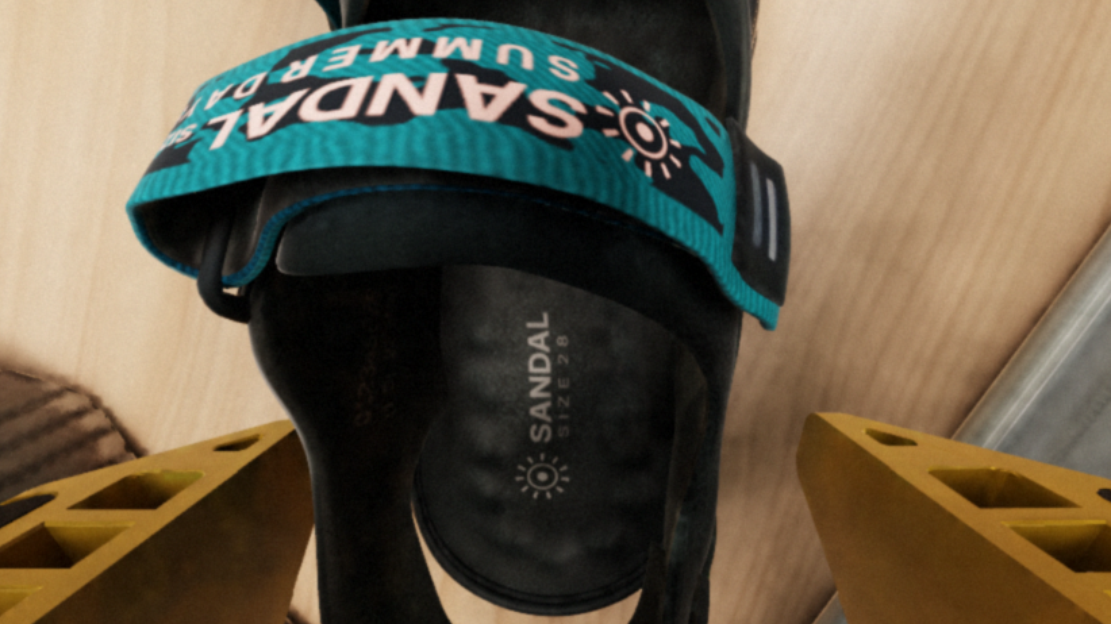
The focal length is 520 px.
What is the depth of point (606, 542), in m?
0.112
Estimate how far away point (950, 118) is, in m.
0.124
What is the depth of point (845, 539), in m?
0.082
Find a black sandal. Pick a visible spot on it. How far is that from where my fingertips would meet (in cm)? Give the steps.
Where the fingertips would meet: pixel (555, 444), depth ≈ 9.6 cm
Black sandal: pixel (502, 289), depth ≈ 10.9 cm
Ahead = object depth - fingertip depth = 10.9 - 9.6 = 1.3 cm
Right of the fingertips ≈ -1.1 cm
Down from the fingertips ≈ -2.7 cm
Straight-line distance = sqrt(ahead^2 + right^2 + down^2) = sqrt(1.3^2 + (-1.1)^2 + (-2.7)^2) = 3.2 cm
